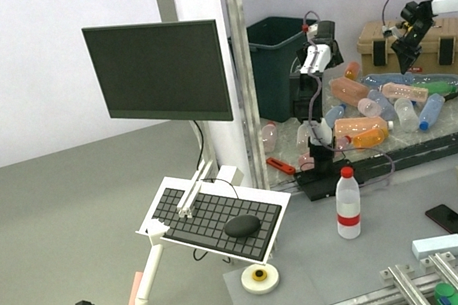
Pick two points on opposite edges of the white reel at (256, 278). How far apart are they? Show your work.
Physical size: about 10.0 cm
Opposite edges: (241, 279), (279, 277)
Apparent size = sqrt((279 - 241)^2 + (279 - 277)^2) = 38 px
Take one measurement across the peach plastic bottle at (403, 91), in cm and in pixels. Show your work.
Physical size: about 19.0 cm
Opposite edges: (377, 88), (427, 95)
Apparent size = sqrt((427 - 377)^2 + (95 - 88)^2) = 50 px
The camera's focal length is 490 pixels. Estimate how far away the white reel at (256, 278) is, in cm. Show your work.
Distance from the camera = focal length * physical size / apparent size = 490 * 10.0 / 38 = 128.9 cm
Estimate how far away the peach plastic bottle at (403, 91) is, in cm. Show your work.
Distance from the camera = focal length * physical size / apparent size = 490 * 19.0 / 50 = 186.2 cm
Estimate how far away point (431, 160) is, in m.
1.612
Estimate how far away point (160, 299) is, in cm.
131.8
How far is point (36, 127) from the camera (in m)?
2.104
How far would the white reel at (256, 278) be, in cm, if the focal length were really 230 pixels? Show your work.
Distance from the camera = focal length * physical size / apparent size = 230 * 10.0 / 38 = 60.5 cm
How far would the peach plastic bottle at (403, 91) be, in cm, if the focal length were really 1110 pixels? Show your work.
Distance from the camera = focal length * physical size / apparent size = 1110 * 19.0 / 50 = 421.8 cm
